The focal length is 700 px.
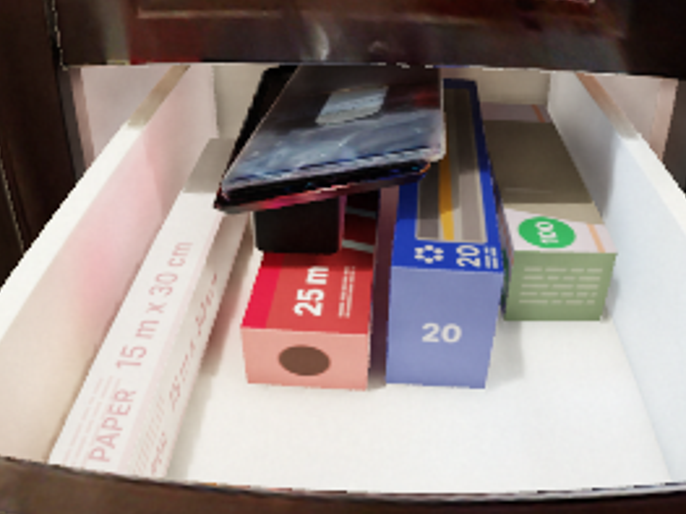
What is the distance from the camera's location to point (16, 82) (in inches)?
15.68

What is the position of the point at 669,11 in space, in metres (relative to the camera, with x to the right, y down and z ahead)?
(0.189, -0.138, 0.354)

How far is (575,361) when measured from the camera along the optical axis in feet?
1.304

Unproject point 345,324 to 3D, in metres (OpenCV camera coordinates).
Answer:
(0.001, 0.035, 0.362)

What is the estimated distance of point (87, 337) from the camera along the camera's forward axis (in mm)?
348

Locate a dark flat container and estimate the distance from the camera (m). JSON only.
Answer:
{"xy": [296, 157], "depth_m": 0.383}

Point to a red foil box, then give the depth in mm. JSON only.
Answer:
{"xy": [283, 335], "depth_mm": 360}

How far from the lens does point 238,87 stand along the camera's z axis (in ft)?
1.996

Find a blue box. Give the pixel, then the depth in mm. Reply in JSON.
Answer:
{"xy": [465, 246], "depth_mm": 353}

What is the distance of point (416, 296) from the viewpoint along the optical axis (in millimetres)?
347

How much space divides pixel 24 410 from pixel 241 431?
0.388 ft

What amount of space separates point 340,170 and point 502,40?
0.388 ft

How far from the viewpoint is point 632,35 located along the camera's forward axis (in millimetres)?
364

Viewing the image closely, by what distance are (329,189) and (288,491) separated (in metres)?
0.226

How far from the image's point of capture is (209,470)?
33.4cm

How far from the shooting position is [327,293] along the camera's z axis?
15.14 inches

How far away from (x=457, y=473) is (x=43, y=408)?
0.200m
